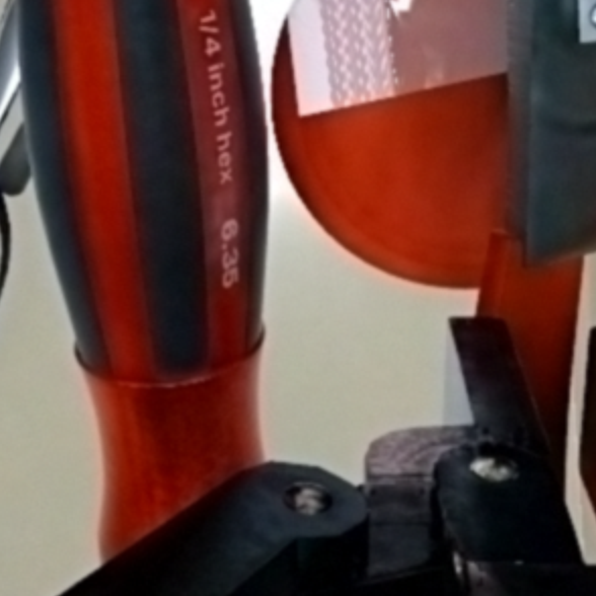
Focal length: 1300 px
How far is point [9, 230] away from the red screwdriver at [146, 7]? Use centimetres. 5.3 centimeters
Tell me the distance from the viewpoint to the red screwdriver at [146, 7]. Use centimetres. 14.9 centimeters
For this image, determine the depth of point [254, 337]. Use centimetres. 18.0 centimeters
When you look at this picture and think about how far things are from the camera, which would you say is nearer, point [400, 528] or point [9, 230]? Point [400, 528]
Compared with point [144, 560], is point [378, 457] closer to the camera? No
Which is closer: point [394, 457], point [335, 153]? Point [394, 457]
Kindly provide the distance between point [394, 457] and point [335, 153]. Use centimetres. 5.9 centimeters
